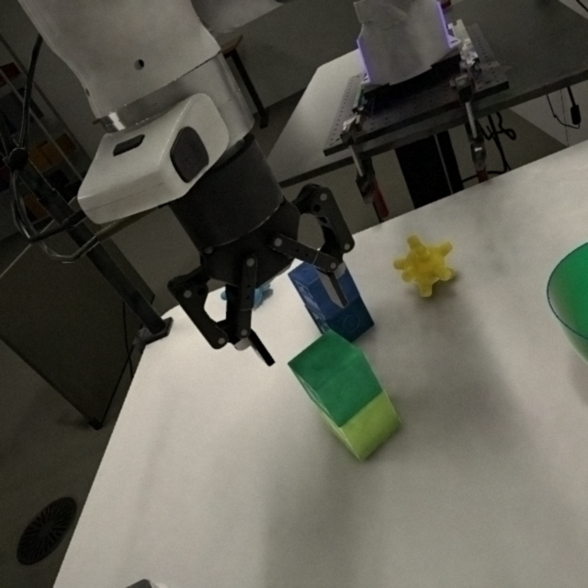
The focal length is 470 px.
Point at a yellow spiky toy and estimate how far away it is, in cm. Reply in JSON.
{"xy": [425, 265], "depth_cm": 56.6}
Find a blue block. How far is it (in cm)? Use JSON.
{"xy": [349, 321], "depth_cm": 57.5}
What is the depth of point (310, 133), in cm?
98.6
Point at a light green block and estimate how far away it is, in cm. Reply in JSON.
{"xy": [380, 424], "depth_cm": 44.7}
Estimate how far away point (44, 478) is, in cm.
173.2
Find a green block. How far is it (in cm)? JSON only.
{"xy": [340, 388], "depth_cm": 40.8}
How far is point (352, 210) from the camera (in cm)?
230.6
